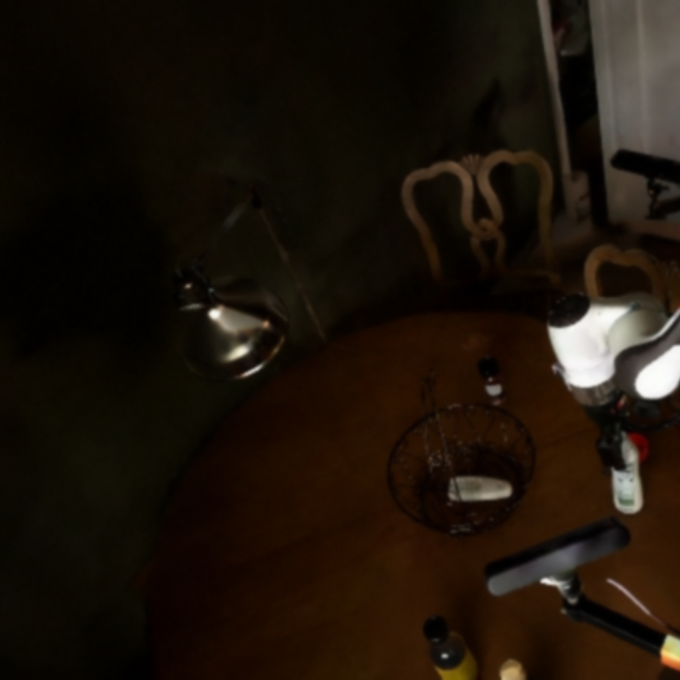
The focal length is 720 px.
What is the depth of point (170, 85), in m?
1.587
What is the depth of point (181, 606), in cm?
149.9
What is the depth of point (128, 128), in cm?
152.3
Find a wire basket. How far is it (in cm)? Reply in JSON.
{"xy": [471, 527], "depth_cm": 131.1}
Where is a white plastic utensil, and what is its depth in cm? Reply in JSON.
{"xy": [476, 487], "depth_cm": 147.6}
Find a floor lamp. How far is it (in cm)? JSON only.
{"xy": [213, 334], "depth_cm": 120.5}
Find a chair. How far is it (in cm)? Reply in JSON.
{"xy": [483, 230], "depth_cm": 232.2}
